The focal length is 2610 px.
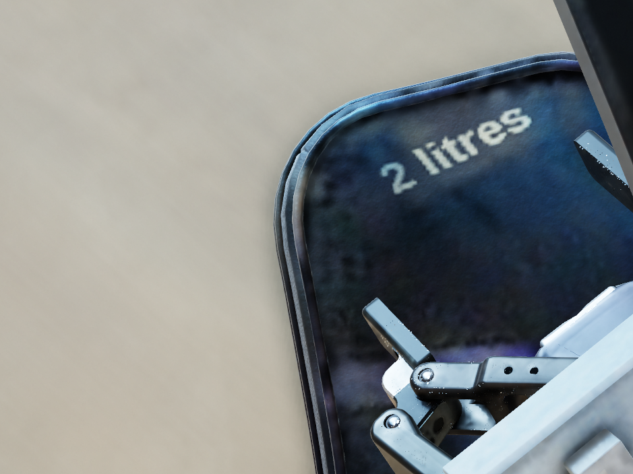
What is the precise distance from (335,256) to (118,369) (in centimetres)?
9.7

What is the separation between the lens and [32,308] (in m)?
0.969

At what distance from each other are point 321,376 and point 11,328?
4.96 inches

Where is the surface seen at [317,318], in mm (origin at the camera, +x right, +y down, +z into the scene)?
(0, 29, 921)

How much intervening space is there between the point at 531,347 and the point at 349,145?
0.320 ft

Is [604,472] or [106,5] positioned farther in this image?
[106,5]

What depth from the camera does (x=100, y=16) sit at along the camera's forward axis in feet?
3.256

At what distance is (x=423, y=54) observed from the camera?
984 mm

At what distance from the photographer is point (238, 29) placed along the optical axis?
3.245ft

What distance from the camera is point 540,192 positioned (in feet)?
3.034

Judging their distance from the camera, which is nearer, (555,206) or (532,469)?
(532,469)

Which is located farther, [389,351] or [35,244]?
[35,244]

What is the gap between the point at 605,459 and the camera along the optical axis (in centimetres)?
69.3

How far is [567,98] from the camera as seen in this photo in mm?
928

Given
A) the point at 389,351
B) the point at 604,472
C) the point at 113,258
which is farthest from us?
the point at 113,258

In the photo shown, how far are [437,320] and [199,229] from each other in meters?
0.105

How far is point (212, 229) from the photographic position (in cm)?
97.2

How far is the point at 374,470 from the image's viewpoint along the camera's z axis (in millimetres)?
913

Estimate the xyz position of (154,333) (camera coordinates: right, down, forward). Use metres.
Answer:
(-0.060, 0.036, 0.965)

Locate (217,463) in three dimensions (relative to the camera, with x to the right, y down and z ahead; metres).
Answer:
(-0.036, 0.083, 0.953)

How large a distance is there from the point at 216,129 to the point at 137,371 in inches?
3.80

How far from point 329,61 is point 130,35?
7.6cm

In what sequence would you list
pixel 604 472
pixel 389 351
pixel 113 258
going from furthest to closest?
pixel 113 258, pixel 389 351, pixel 604 472
